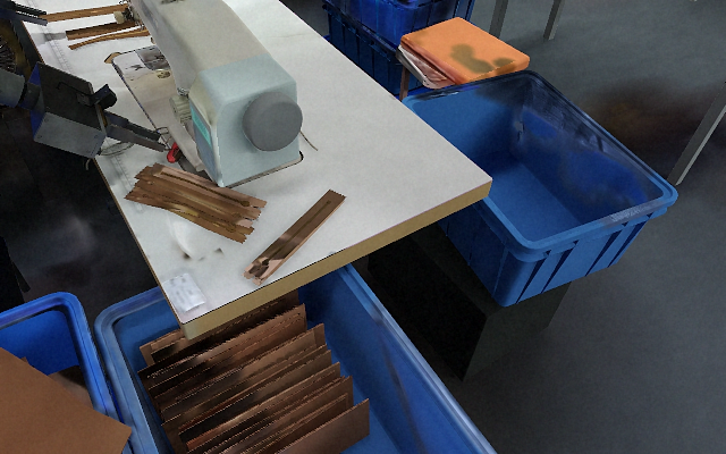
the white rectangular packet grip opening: 3.7 cm
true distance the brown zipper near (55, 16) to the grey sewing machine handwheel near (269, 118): 75.1 cm
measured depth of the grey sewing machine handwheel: 68.9 cm
